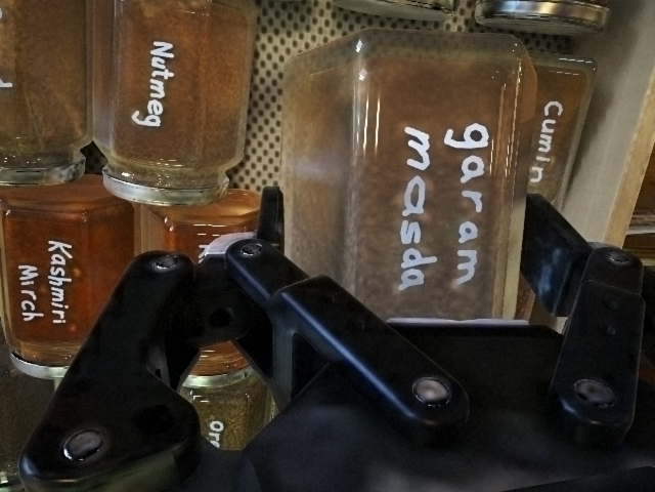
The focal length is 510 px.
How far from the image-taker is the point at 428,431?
73 mm

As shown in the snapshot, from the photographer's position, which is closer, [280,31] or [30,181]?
[30,181]

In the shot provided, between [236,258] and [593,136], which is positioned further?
[593,136]

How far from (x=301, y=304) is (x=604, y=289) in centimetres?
6.1

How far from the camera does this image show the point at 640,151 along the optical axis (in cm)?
25.1

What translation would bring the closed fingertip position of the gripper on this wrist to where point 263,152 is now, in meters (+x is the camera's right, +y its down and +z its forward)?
(-0.062, -0.043, 0.136)

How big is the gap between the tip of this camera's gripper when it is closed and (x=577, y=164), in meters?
0.171

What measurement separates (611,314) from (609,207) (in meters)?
0.192

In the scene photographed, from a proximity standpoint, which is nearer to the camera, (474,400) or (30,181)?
(474,400)

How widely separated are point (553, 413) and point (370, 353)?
0.096ft

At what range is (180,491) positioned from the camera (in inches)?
2.94

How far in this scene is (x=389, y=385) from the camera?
3.06 inches

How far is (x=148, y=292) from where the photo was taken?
4.02 inches

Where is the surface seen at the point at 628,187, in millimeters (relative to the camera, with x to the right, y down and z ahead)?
(151, -30, 257)

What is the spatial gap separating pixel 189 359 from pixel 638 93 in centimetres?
24.4

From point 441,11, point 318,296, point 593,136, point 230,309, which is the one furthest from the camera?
point 593,136

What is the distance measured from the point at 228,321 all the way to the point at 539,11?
21.1cm

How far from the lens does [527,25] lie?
26.8cm

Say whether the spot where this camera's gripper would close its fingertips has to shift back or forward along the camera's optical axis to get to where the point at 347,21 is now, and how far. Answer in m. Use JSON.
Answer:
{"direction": "forward", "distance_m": 0.116}

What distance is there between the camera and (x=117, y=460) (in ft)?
0.227

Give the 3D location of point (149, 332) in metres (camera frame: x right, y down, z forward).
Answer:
(-0.032, 0.016, 0.092)

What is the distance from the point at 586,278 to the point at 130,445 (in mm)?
98

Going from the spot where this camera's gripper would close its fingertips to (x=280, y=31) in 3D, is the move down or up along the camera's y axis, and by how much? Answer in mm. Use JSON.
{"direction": "up", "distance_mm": 107}

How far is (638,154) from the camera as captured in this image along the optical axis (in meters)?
0.251

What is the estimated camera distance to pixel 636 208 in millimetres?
835

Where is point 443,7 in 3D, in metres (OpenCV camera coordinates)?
(0.054, -0.110, 0.236)

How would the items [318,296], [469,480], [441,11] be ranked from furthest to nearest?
1. [441,11]
2. [318,296]
3. [469,480]
